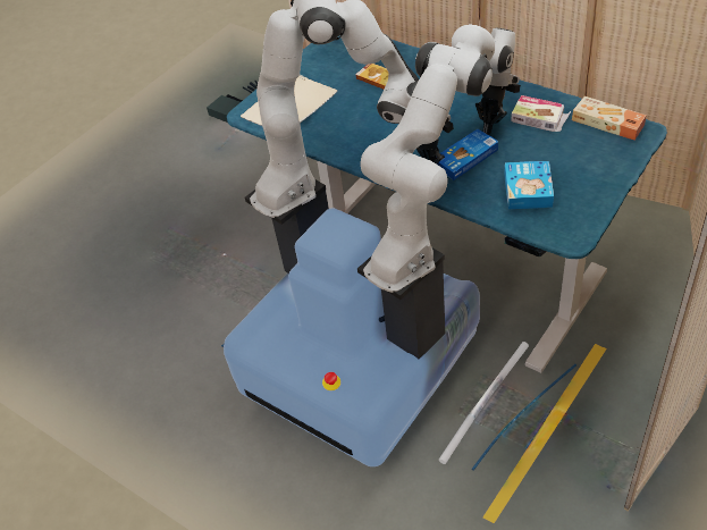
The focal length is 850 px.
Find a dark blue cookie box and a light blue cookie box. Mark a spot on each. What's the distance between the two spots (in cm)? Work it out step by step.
Dark blue cookie box: pixel (463, 161), depth ≈ 278.6 cm
Light blue cookie box: pixel (523, 179), depth ≈ 269.5 cm
Offset across the image ≈ 19.7 cm
Depth offset = 278.6 − 269.5 = 9.1 cm
Straight-line distance = √(offset across the image² + depth offset²) = √(19.7² + 9.1²) = 21.7 cm
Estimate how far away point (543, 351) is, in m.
3.190
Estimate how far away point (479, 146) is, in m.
2.829
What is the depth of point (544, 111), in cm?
292.8
